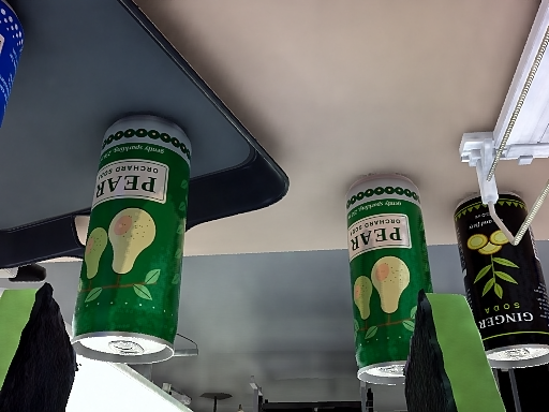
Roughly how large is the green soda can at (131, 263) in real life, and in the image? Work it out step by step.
True size ≈ 13.7 cm
Opposite edges: (120, 363), (149, 115)
Apparent size = √((149 - 120)² + (363 - 115)²) = 250 px
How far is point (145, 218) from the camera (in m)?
0.303
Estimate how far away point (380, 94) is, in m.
0.329
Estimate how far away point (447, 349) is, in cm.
8.9
